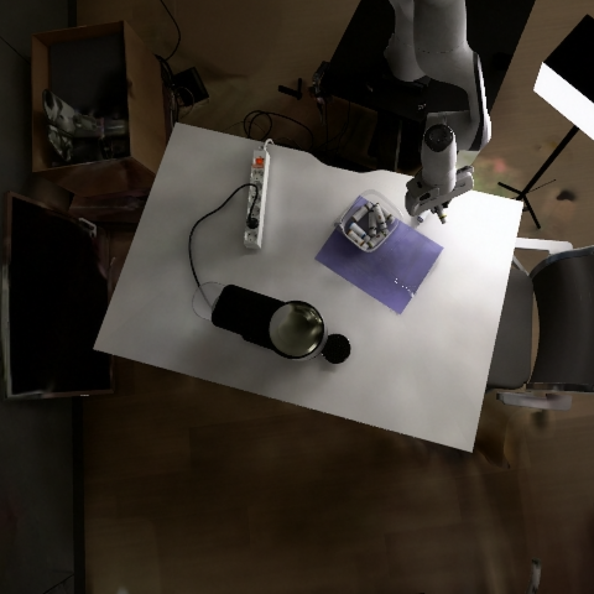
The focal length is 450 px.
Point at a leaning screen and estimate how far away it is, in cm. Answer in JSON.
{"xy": [50, 361], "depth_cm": 182.3}
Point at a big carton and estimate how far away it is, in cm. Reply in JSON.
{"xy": [121, 120], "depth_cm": 187.0}
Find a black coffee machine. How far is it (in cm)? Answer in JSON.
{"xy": [251, 318], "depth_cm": 109.7}
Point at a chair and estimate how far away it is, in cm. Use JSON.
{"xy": [574, 280], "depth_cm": 138.6}
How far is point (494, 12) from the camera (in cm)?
156.9
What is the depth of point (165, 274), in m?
1.430
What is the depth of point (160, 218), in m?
1.466
